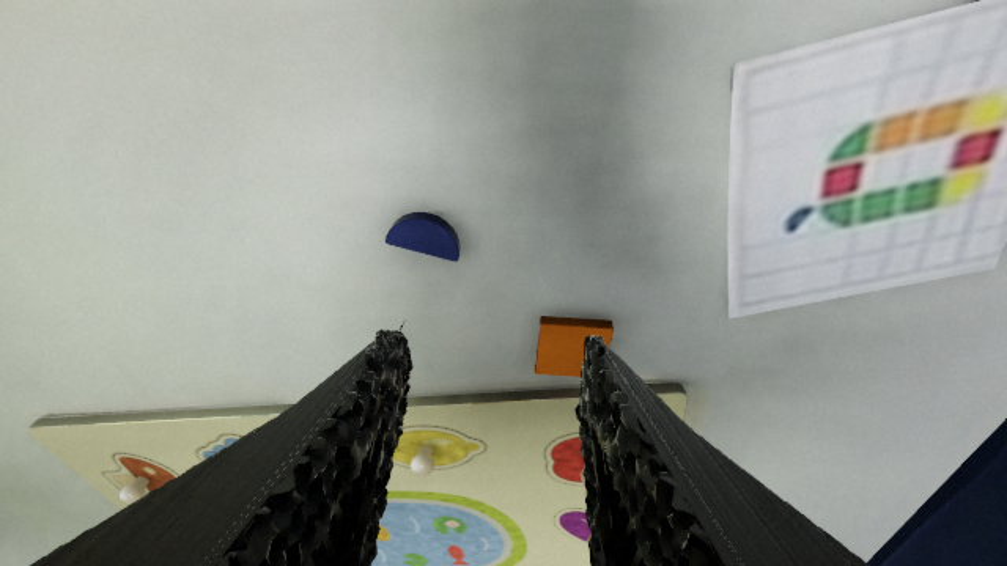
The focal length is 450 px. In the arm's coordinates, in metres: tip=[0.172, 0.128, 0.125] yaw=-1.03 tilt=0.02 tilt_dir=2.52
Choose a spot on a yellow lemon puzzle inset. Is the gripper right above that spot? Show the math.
Yellow lemon puzzle inset: at (430, 441)
Spot straight below the gripper: (504, 236)
Gap right in the image ≈ -0.028 m
Gap up in the image ≈ -0.105 m
Image right, in the arm's axes = (cos(yaw), sin(yaw)) = (cos(-1.03), sin(-1.03)) = (0.515, -0.857)
Image up, in the arm's axes = (-sin(yaw), cos(yaw)) = (0.857, 0.515)
Move = gap right × image right + gap up × image up = -0.028 × (0.515, -0.857) + (-0.105) × (0.857, 0.515) = (-0.104, -0.030) m
Goal = tip + move = (0.172, 0.128) + (-0.104, -0.030) = (0.068, 0.098) m
Length of the move = √((-0.104)² + (-0.030)²) = 0.108 m
Lined up (within 0.02 m)? 0.108 ≥ 0.02, so no
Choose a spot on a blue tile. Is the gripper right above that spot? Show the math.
Blue tile: at (431, 230)
Spot straight below the gripper: (504, 236)
Gap right in the image ≈ -0.022 m
Gap up in the image ≈ 0.004 m
Image right, in the arm's axes = (cos(yaw), sin(yaw)) = (cos(-1.03), sin(-1.03)) = (0.515, -0.857)
Image up, in the arm's axes = (-sin(yaw), cos(yaw)) = (0.857, 0.515)
Move = gap right × image right + gap up × image up = -0.022 × (0.515, -0.857) + 0.004 × (0.857, 0.515) = (-0.008, 0.021) m
Goal = tip + move = (0.172, 0.128) + (-0.008, 0.021) = (0.164, 0.149) m
Length of the move = √((-0.008)² + 0.021²) = 0.022 m
Lined up (within 0.02 m)? 0.022 ≥ 0.02, so no
